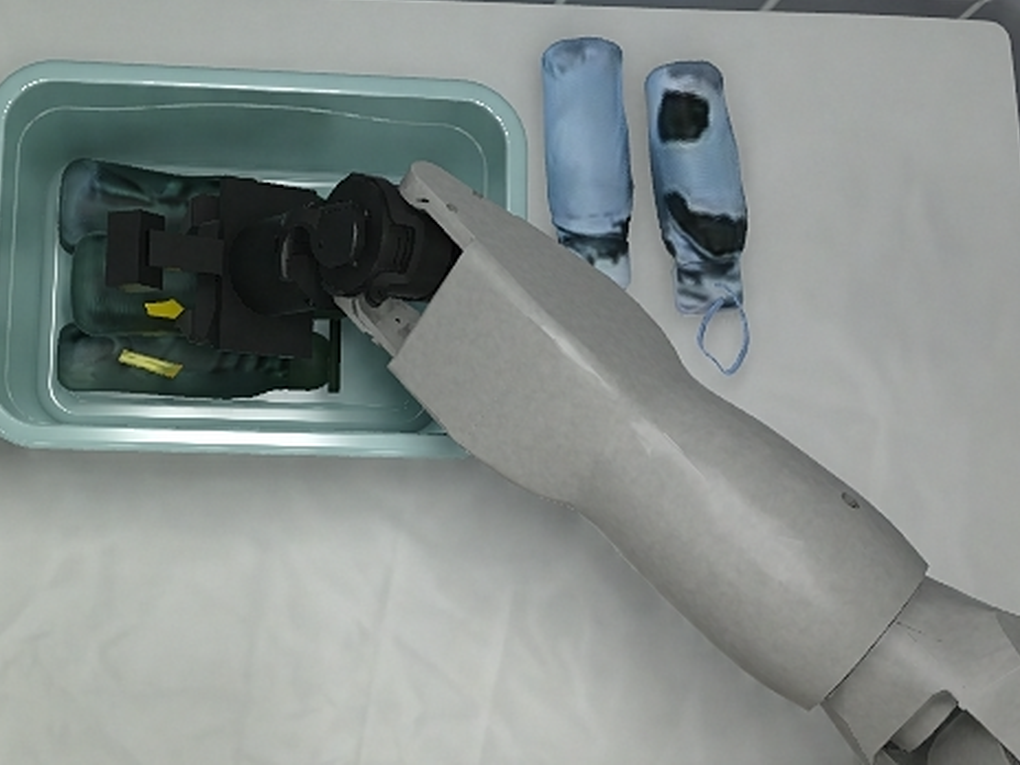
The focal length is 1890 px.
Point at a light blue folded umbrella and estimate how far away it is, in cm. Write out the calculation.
Location: (579, 154)
Edges: (545, 168), (630, 161)
Apparent size = √((630 − 545)² + (168 − 161)²) = 85 px
Actual size ≈ 5.7 cm
Depth = focal length × actual size / apparent size = 1890 × 5.7 / 85 = 126.7 cm
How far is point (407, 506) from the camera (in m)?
1.248
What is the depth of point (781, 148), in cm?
132.2
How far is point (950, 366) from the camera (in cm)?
131.0
